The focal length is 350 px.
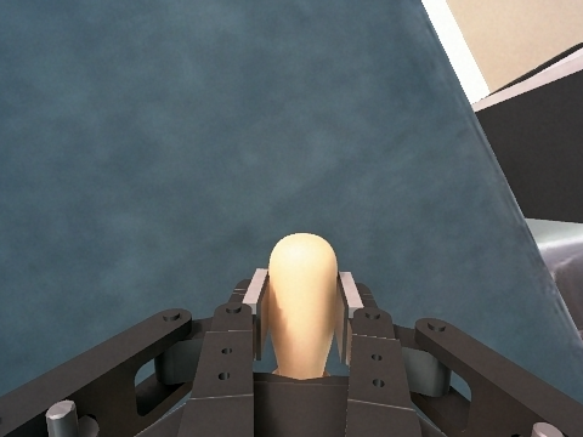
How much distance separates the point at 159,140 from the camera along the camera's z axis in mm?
204

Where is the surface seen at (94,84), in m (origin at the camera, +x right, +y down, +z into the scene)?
(-0.114, -0.077, 0.200)

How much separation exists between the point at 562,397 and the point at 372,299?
0.065 m

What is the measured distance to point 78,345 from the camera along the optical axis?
210mm

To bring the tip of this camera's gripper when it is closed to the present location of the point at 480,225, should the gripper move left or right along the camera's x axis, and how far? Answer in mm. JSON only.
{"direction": "right", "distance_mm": 117}

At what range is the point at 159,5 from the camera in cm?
19.9

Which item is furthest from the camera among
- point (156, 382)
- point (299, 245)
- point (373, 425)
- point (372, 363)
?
point (299, 245)

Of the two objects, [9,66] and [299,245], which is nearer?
[299,245]

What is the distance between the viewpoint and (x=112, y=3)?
7.76 inches

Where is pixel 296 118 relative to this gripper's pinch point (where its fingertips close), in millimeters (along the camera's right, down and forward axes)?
(-2, -95, 59)

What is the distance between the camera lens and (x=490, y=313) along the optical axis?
0.226 meters

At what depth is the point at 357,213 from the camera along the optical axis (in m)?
0.215

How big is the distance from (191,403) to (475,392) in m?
0.068

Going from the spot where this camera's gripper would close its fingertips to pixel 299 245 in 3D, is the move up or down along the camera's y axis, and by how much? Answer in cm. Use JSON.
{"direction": "up", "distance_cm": 2.3}

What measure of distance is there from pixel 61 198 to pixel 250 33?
0.147 meters

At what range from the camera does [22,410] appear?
69 mm

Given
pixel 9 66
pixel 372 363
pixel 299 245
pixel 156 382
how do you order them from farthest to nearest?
pixel 9 66
pixel 299 245
pixel 156 382
pixel 372 363

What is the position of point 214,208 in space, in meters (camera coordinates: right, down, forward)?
(-0.047, -0.006, 0.209)

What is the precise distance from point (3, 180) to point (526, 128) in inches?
16.85

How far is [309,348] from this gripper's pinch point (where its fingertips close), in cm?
2.3

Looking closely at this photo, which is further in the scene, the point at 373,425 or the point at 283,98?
the point at 283,98

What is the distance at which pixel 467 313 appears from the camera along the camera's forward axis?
225mm

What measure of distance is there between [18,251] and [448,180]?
0.263 m

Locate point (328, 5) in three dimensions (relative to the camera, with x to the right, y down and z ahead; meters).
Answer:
(0.022, -0.127, 0.205)

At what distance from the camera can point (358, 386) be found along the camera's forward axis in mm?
70

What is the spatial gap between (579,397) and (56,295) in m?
0.347

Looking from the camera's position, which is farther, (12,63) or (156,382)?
(12,63)
